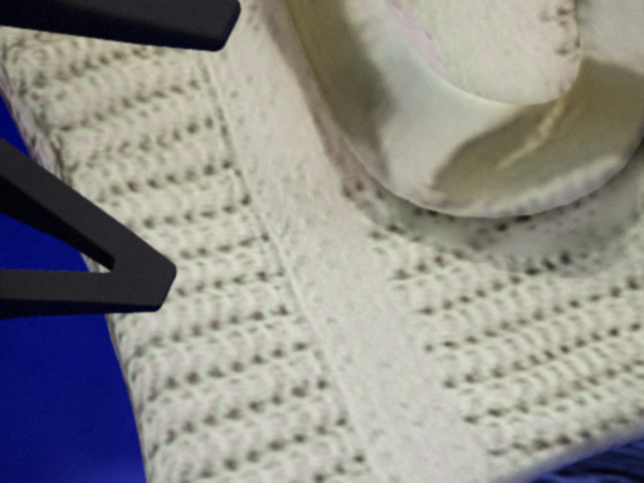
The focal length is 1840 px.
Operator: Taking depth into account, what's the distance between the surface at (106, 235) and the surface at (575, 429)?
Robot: approx 219 millimetres
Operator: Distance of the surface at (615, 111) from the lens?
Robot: The camera is 673 millimetres from the surface at (615, 111).
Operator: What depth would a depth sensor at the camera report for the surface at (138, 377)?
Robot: Its depth is about 634 millimetres.
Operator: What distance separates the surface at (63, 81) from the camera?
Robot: Maybe 699 millimetres.
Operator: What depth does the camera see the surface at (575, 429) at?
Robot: Roughly 622 millimetres.
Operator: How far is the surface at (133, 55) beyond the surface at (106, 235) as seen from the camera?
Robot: By about 245 millimetres.
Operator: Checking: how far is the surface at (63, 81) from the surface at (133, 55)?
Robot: approx 30 millimetres
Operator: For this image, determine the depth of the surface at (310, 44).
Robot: The depth is 675 millimetres.
